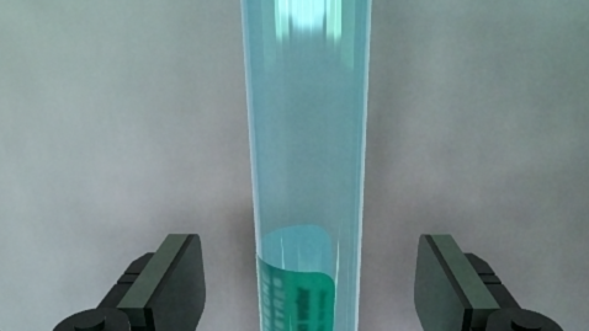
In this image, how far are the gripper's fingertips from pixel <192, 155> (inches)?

About 2 in from pixel <192, 155>.

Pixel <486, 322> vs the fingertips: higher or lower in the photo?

In the photo, pixel <486, 322> appears lower than the fingertips.

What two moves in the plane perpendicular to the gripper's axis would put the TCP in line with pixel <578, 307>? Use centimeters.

Move 9 cm to the right and 3 cm down.

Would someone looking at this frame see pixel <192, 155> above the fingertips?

Yes.

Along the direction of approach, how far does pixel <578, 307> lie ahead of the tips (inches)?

1 in or so.

